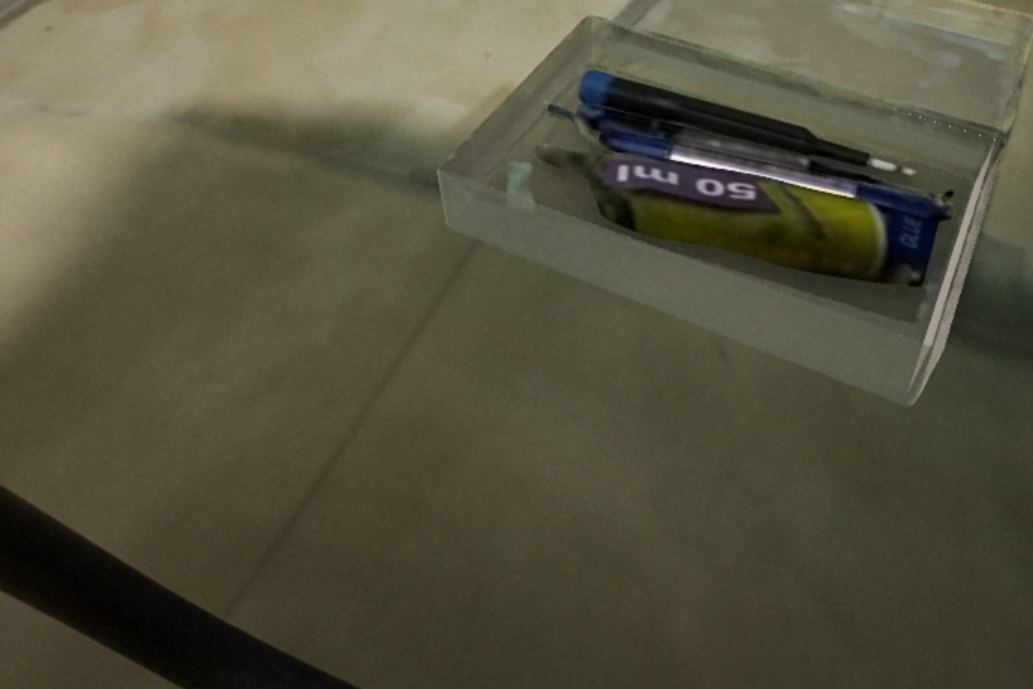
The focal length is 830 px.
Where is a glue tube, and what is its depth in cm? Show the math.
Location: (857, 238)
Edges: (580, 177), (931, 257)
Size in pixels = sqrt((931 - 580)^2 + (257 - 177)^2) = 360 px
Physical size: about 12.5 cm
Depth = focal length * physical size / size in pixels = 830 * 12.5 / 360 = 28.8 cm
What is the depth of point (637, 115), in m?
0.326
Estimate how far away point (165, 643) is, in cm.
18.5
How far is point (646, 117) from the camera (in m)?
0.326
